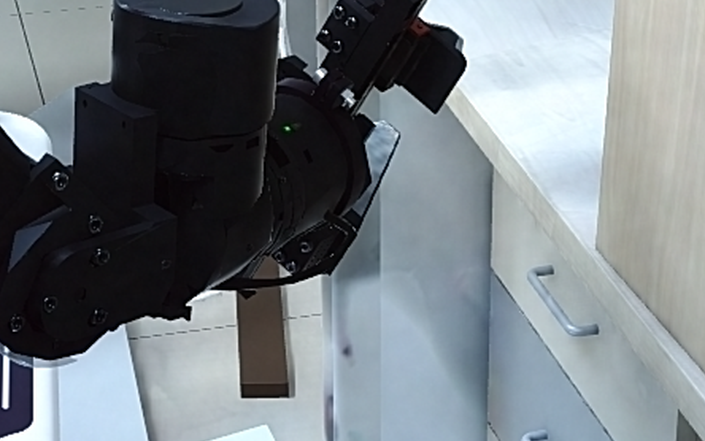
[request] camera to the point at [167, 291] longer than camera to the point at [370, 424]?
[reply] nope
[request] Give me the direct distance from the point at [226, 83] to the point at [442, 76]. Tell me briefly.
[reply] About 13 centimeters.
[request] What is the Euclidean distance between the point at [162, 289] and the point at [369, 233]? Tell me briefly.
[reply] Close to 104 centimeters.
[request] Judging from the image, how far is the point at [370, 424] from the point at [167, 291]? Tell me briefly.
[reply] approx 114 centimeters
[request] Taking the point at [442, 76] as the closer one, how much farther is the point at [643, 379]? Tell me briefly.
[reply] Something like 65 centimeters.
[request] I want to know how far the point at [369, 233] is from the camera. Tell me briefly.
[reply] I'd say 176 centimeters.
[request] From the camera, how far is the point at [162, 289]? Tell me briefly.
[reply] Close to 72 centimeters.
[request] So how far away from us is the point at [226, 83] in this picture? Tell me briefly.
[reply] 71 centimeters.
